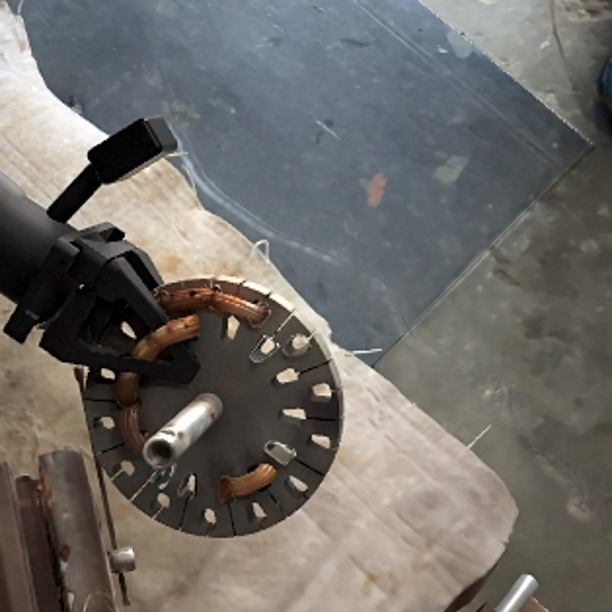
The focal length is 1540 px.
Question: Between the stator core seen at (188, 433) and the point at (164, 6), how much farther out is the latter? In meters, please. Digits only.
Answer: 0.71

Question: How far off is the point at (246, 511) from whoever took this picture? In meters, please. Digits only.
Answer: 0.89

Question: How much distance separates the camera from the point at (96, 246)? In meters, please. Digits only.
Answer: 0.87

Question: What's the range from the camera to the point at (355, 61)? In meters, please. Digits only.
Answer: 1.52

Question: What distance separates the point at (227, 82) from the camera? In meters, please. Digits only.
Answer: 1.50

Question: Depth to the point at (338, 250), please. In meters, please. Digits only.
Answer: 1.46

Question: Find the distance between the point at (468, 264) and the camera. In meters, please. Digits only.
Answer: 1.47

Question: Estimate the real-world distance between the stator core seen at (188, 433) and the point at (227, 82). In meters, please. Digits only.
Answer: 0.75

